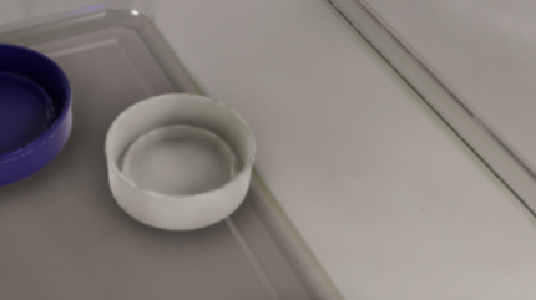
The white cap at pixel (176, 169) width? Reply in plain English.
It measures about 3.1 centimetres.
